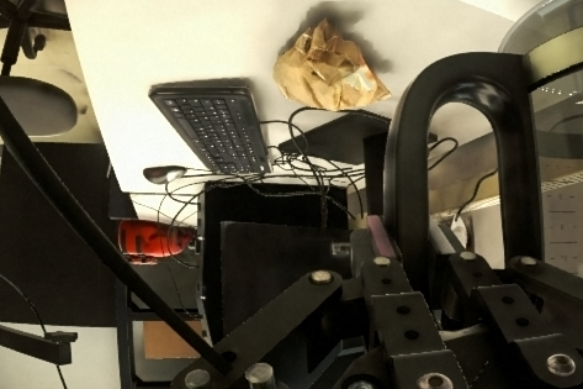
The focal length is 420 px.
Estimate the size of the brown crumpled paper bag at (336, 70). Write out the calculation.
True size ≈ 10.3 cm
Edges: (294, 101), (361, 54)
Apparent size = √((361 - 294)² + (101 - 54)²) = 82 px
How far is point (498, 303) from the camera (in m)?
0.091
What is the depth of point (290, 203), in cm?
123.7
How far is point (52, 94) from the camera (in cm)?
103.9
